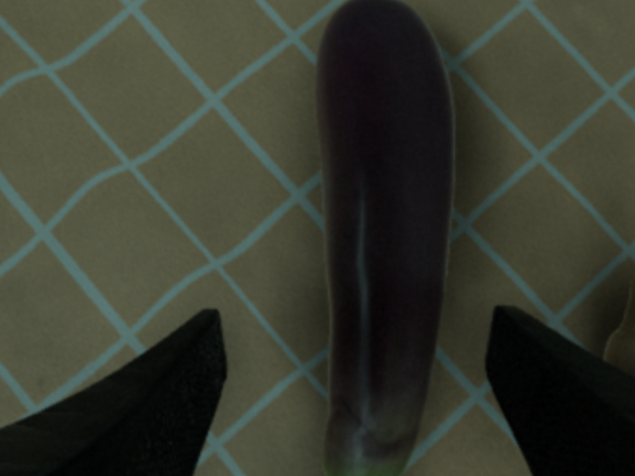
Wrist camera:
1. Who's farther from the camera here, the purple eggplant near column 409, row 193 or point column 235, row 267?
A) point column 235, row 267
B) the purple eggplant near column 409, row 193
A)
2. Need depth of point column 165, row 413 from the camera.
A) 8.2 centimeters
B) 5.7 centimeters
A)
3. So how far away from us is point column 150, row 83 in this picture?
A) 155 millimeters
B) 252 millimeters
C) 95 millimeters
A)
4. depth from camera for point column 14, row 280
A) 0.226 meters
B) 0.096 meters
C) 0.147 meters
C)
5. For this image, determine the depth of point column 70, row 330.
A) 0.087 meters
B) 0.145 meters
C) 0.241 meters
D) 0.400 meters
B)
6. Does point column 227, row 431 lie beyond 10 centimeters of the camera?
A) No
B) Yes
B)
